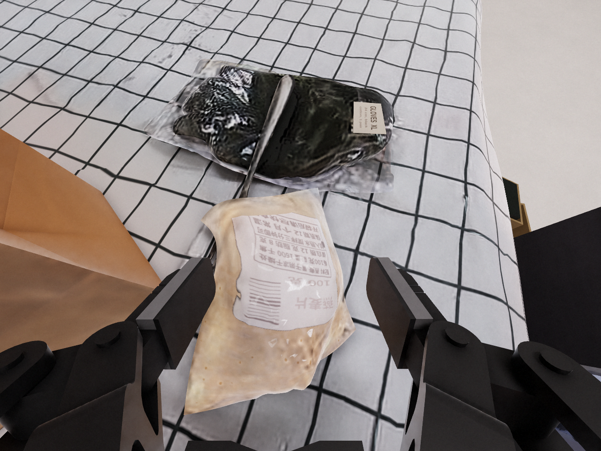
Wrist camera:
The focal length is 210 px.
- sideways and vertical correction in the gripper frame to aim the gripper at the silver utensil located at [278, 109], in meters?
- left 0.014 m, then up 0.080 m
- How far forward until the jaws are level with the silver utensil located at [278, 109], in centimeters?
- 12.4 cm
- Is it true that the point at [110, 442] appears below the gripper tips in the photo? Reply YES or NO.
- YES
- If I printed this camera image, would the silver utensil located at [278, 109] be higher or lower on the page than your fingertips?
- higher
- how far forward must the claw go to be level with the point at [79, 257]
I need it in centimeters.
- 1.9 cm
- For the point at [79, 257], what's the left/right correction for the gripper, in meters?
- left 0.119 m
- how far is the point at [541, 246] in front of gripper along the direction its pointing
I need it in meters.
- 0.135 m
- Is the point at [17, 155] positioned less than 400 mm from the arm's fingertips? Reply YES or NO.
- YES
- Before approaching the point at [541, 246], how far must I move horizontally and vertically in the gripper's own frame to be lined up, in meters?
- right 0.284 m, then down 0.060 m
